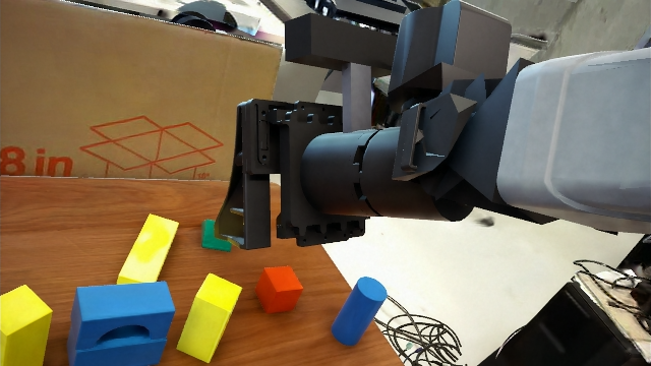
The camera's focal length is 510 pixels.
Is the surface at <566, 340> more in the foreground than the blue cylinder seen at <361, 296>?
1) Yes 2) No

2)

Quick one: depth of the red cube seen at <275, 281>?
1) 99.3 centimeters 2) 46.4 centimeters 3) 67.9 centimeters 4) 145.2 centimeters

2)

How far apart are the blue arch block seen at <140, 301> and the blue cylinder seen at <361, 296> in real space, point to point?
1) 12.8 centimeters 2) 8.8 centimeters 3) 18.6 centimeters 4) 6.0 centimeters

3)

